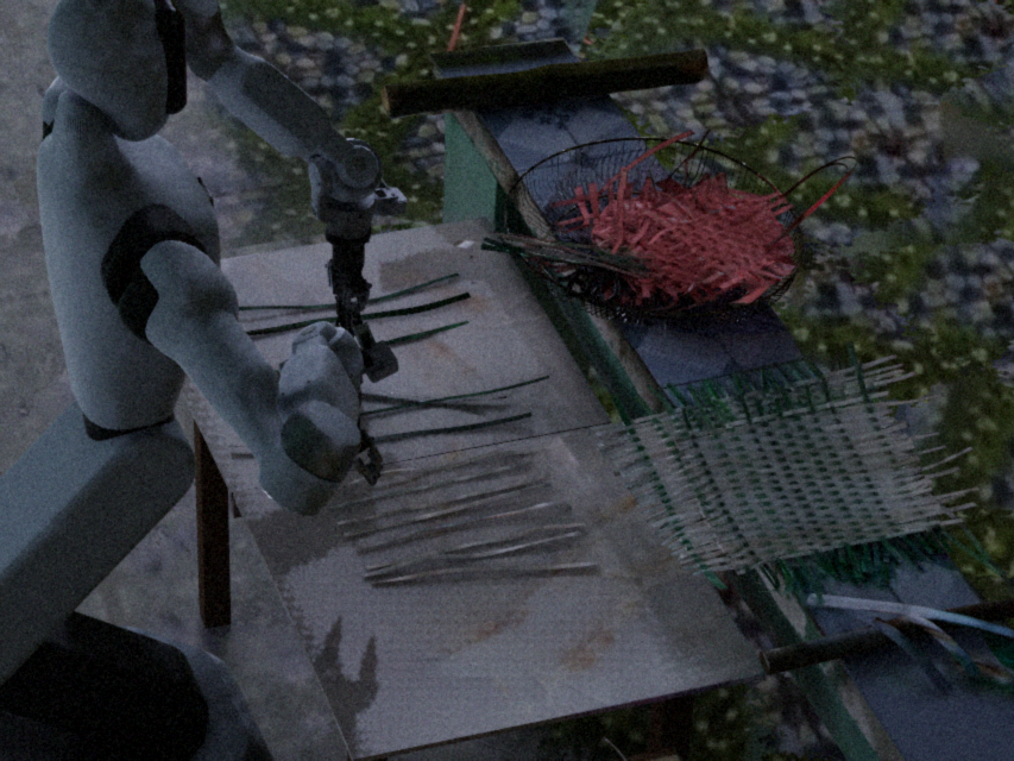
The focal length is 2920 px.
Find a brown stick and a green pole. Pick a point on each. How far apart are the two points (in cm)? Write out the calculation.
Brown stick: at (799, 660), depth: about 384.7 cm
Green pole: at (395, 99), depth: about 479.9 cm
Offset across the image: about 102.6 cm
Depth offset = 479.9 - 384.7 = 95.2 cm
Straight-line distance = sqrt(offset across the image^2 + depth offset^2) = sqrt(102.6^2 + 95.2^2) = 140.0 cm
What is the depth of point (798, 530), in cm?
407.2
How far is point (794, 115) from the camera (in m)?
6.266
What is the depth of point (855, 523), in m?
4.091
